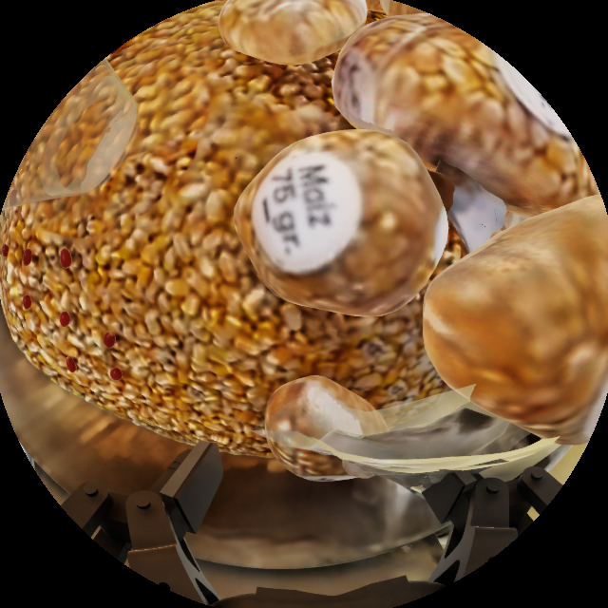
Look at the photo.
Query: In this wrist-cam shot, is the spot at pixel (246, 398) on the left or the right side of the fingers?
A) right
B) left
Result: B
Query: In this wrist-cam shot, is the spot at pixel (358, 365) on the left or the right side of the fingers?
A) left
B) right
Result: B
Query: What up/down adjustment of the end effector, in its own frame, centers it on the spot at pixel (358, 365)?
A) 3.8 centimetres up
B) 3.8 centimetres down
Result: A
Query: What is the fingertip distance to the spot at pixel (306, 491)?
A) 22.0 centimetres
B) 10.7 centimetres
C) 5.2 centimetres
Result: C
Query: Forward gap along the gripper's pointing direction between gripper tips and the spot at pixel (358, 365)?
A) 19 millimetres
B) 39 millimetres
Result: A
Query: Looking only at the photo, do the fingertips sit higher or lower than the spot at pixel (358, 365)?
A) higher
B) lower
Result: B
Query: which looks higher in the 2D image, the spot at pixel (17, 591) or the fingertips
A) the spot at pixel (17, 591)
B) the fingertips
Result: B
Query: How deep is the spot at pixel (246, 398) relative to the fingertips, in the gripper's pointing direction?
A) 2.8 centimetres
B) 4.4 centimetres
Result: A
